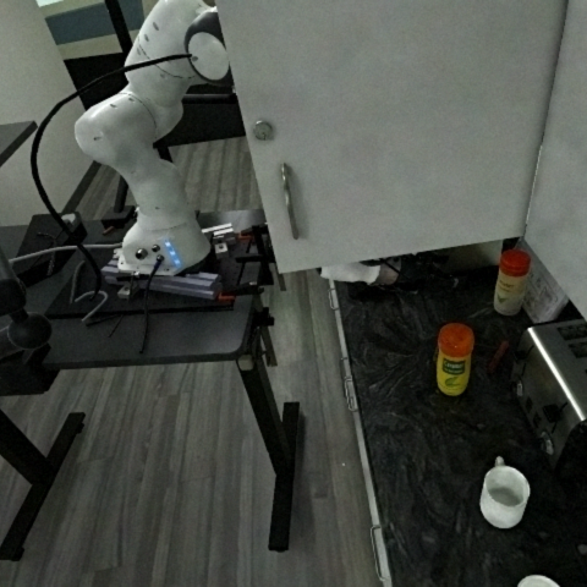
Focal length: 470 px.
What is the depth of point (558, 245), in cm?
64.9
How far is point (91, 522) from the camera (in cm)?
182.8
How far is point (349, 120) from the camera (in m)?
0.60
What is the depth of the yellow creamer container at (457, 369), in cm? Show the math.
Real size ~ 7.1 cm
Opposite edges: (436, 370), (469, 376)
Size in the image = sqrt((469 - 436)**2 + (376 - 370)**2) = 34 px
Distance from the camera = focal length * real size / size in the image = 470 * 7.1 / 34 = 98.1 cm
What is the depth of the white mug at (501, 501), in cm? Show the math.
Real size ~ 11.1 cm
Opposite edges: (494, 525), (513, 467)
Size in the image = sqrt((513 - 494)**2 + (525 - 467)**2) = 61 px
Distance from the camera = focal length * real size / size in the image = 470 * 11.1 / 61 = 85.5 cm
